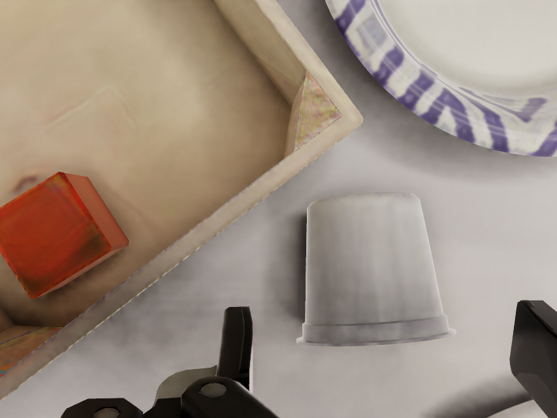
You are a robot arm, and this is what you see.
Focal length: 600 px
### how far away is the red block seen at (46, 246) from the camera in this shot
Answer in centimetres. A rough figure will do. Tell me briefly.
About 18 centimeters.

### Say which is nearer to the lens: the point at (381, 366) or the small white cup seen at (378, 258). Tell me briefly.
the small white cup seen at (378, 258)

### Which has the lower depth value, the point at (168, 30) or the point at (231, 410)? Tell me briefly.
Going with the point at (231, 410).

